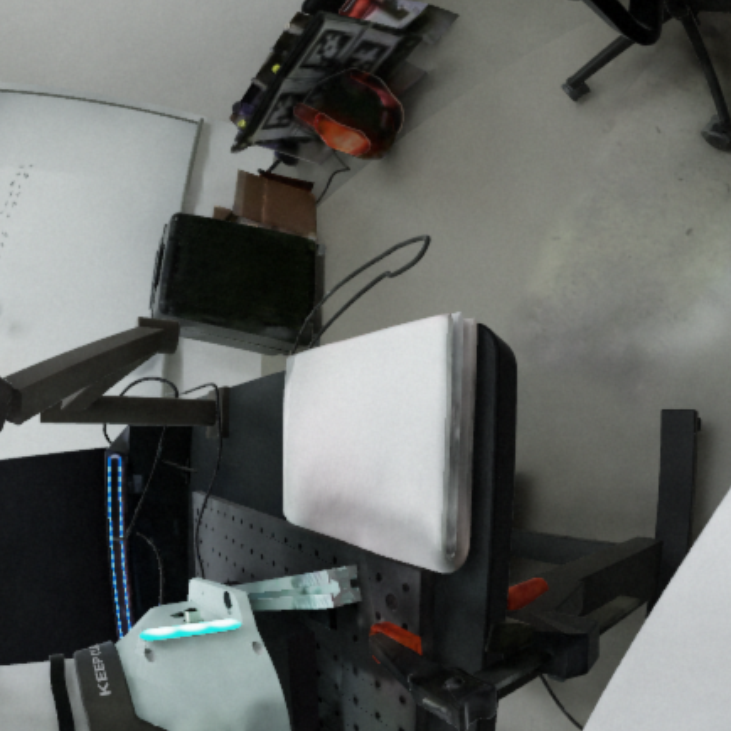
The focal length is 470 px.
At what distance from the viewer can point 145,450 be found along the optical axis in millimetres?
622

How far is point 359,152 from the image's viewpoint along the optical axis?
1508mm

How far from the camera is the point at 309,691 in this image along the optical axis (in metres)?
0.307

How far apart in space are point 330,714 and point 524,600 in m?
0.180

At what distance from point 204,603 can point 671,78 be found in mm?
1351

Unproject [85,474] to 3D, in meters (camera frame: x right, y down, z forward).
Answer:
(-0.409, 0.133, 0.588)

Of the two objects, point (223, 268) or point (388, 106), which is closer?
point (388, 106)

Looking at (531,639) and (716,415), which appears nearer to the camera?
(531,639)

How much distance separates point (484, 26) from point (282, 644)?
1867mm

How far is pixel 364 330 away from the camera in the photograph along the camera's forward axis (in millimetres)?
1656

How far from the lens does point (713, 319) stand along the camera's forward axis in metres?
0.735

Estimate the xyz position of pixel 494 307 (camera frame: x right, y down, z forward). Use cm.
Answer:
(33.0, -15.9, 119.8)

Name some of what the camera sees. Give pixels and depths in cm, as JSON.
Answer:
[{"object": "folded white cloth", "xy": [376, 437], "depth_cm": 25.9}]

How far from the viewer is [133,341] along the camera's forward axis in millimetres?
345

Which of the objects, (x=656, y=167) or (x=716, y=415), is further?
(x=656, y=167)

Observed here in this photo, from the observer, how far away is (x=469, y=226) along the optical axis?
4.307ft

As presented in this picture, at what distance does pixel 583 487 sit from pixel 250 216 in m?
1.594

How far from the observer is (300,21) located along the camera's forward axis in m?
1.283
